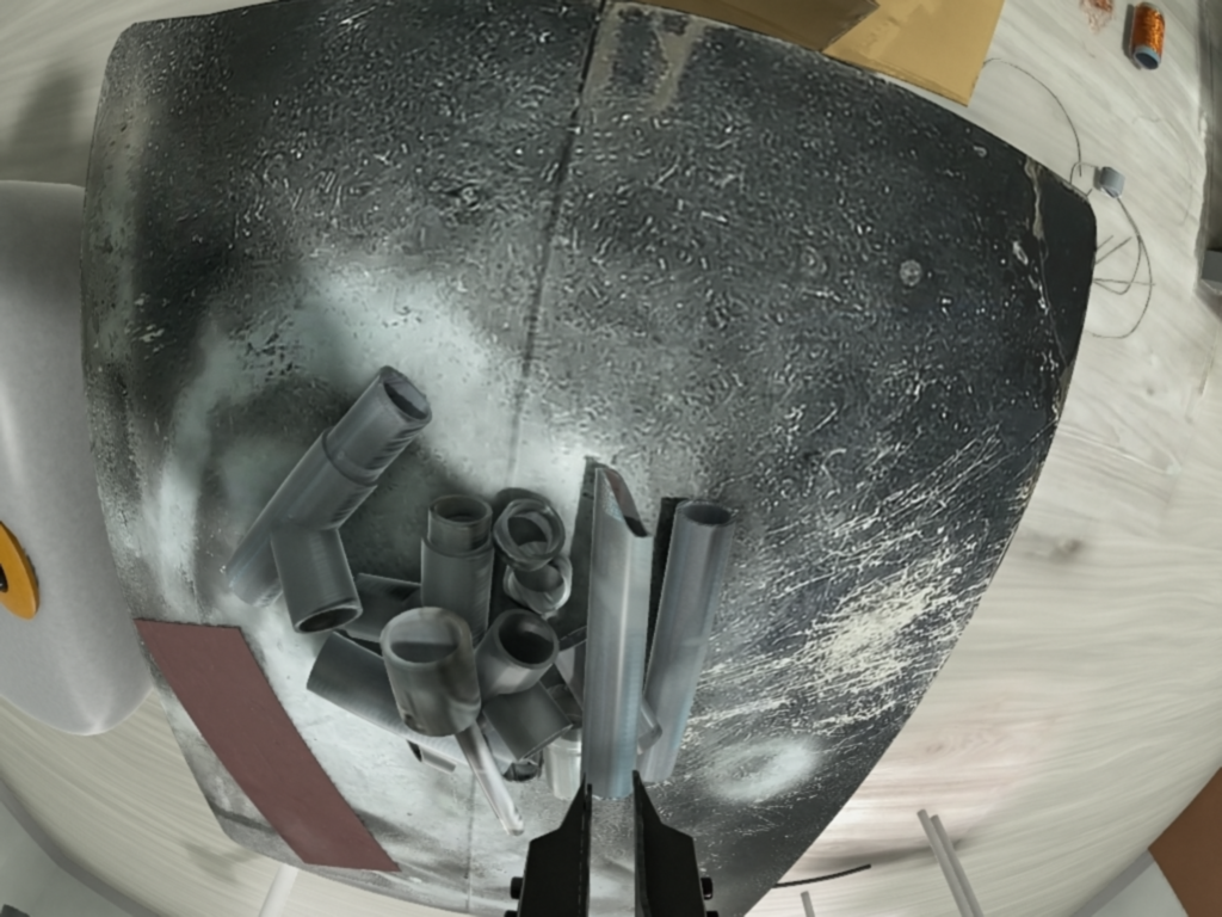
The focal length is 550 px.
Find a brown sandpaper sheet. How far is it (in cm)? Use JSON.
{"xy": [279, 791], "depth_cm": 28.3}
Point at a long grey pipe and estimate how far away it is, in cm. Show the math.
Position in the image: (613, 775)
Edges: (587, 633), (646, 636)
Size in the image = √((646 − 587)² + (636 − 633)²) = 59 px
True size ≈ 2.1 cm
Depth = focal length × true size / size in the image = 550 × 2.1 / 59 = 19.6 cm
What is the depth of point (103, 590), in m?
0.289
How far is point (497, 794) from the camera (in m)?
0.212
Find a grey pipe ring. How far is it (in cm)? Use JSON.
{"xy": [544, 598], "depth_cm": 21.4}
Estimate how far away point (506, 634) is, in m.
0.212
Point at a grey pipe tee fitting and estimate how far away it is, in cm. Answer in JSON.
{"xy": [304, 528], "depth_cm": 17.8}
